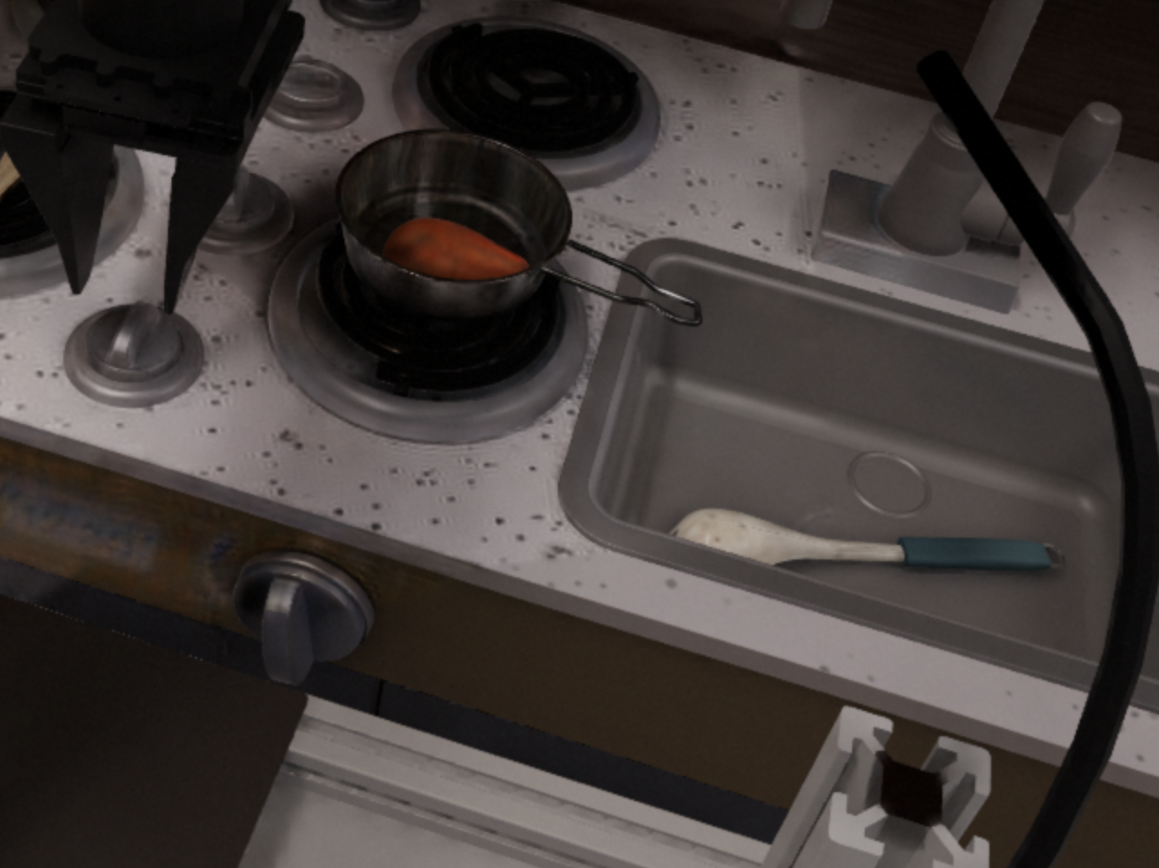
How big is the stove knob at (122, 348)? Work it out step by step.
Real size ≈ 3.6 cm
Edges: (88, 362), (176, 328)
Size in pixels = √((176 - 88)² + (362 - 328)²) = 94 px
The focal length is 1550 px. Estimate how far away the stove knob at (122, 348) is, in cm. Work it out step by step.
Depth = focal length · real size / size in pixels = 1550 · 3.6 / 94 = 59.4 cm
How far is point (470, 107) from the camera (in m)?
0.744
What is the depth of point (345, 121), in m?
0.742
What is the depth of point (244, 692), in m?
0.471
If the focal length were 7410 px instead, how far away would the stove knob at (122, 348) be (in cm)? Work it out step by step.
Depth = focal length · real size / size in pixels = 7410 · 3.6 / 94 = 283.8 cm
